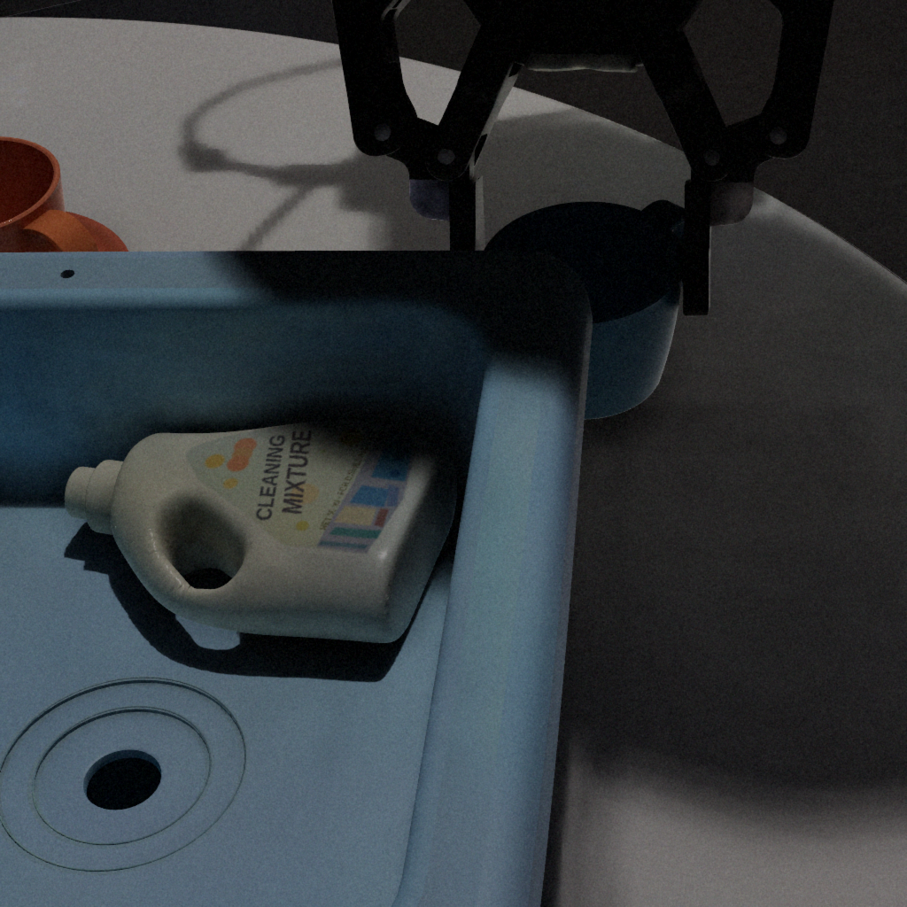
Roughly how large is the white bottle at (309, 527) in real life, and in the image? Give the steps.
Physical size ≈ 9.9 cm
Edges: (66, 510), (446, 537)
Size in pixels = sqrt((446 - 66)^2 + (537 - 510)^2) = 381 px
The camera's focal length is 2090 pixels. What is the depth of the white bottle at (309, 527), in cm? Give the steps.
Depth = focal length * physical size / size in pixels = 2090 * 9.9 / 381 = 54.3 cm
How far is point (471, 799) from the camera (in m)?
0.396
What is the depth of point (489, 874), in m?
0.382
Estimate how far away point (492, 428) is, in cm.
47.8
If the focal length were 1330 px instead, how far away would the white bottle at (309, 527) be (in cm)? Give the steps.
Depth = focal length * physical size / size in pixels = 1330 * 9.9 / 381 = 34.6 cm
